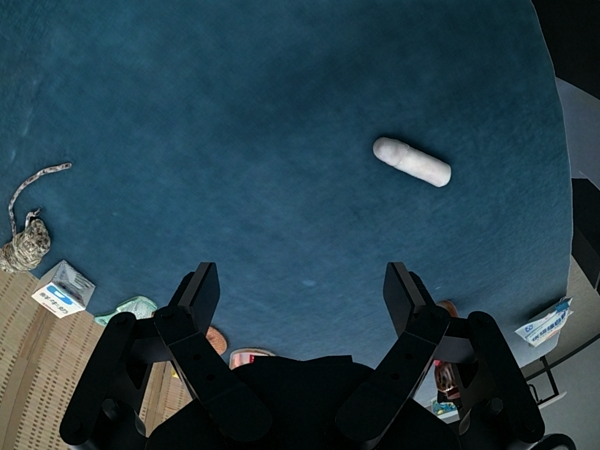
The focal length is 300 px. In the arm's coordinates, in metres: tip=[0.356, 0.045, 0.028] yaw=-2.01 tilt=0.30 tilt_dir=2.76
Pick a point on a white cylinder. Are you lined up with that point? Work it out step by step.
White cylinder: at (437, 171)
Spot straight below the gripper: (298, 160)
Offset right in the image ≈ 0.118 m
Offset up in the image ≈ 0.000 m
Image right, in the arm's axes = (cos(yaw), sin(yaw)) = (cos(-2.01), sin(-2.01)) = (-0.425, -0.905)
Image up, in the arm's axes = (-sin(yaw), cos(yaw)) = (0.905, -0.425)
Move = offset right × image right + offset up × image up = 0.118 × (-0.425, -0.905) + 0.000 × (0.905, -0.425) = (-0.050, -0.107) m
New position = tip + move = (0.356, 0.045) + (-0.050, -0.107) = (0.306, -0.062) m
Distance to move = √((-0.050)² + (-0.107)²) = 0.118 m
Lined up (within 0.02 m)? 0.118 ≥ 0.02, so no
